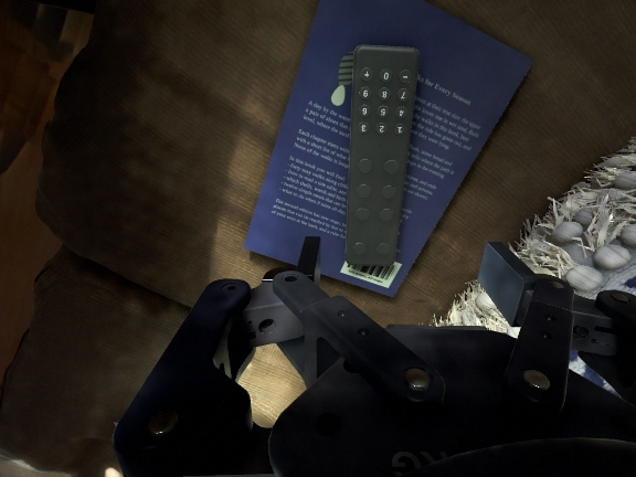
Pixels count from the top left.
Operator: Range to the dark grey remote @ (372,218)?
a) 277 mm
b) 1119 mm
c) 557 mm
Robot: a) 277 mm
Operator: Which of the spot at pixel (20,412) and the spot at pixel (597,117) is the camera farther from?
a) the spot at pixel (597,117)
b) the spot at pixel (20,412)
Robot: b) the spot at pixel (20,412)
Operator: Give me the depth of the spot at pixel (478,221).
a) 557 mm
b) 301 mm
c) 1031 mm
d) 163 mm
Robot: b) 301 mm
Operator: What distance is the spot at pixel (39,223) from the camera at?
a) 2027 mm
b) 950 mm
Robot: b) 950 mm
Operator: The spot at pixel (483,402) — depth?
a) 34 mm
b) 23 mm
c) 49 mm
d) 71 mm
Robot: d) 71 mm
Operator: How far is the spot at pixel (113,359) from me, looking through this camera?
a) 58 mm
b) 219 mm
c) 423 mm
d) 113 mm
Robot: c) 423 mm
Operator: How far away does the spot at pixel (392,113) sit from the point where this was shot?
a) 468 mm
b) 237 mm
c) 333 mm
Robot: b) 237 mm
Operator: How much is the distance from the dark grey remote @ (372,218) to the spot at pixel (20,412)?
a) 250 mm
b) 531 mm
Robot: b) 531 mm
